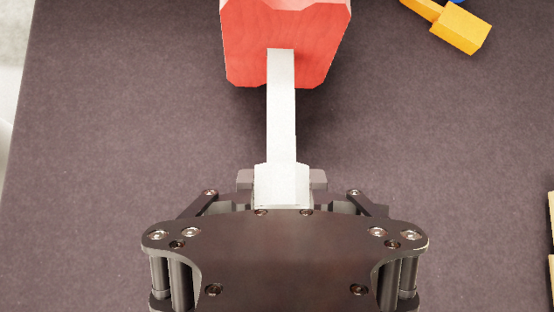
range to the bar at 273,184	6.6 inches
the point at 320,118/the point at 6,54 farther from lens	the point at 6,54
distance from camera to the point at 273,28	7.0 inches
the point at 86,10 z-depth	9.7 inches
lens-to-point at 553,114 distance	10.1 inches
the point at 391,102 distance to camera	9.7 inches
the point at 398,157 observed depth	9.4 inches
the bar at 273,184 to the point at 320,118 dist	3.4 inches
